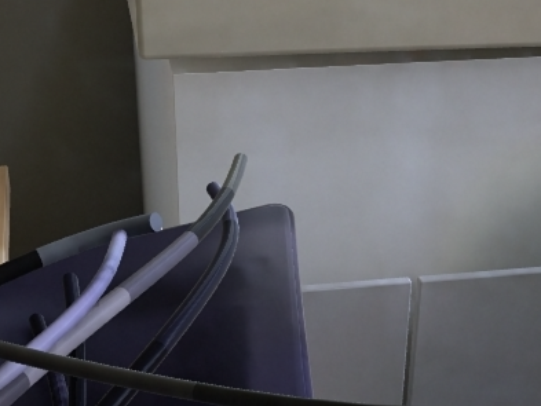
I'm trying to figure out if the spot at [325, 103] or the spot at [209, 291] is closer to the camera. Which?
the spot at [209, 291]
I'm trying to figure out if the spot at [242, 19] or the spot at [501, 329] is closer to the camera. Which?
the spot at [242, 19]
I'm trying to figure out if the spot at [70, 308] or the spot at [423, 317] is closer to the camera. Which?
the spot at [70, 308]
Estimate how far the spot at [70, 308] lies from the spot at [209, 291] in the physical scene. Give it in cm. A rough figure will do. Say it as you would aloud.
eight centimetres
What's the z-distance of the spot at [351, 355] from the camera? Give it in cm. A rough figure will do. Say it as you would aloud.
ninety-three centimetres
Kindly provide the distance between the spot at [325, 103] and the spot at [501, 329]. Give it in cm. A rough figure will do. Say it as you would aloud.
thirty-two centimetres
